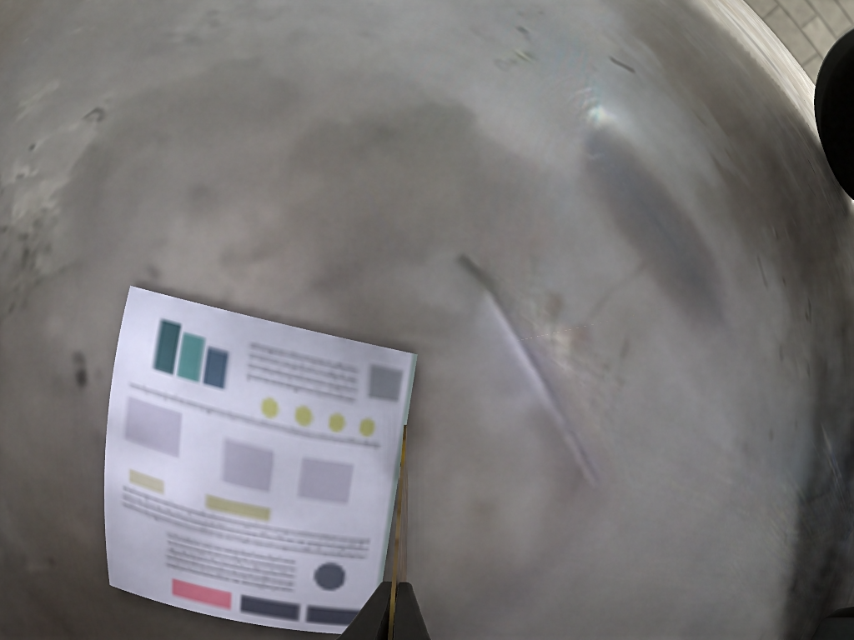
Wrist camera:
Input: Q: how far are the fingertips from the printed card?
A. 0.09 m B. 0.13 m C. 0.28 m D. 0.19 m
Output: A. 0.09 m
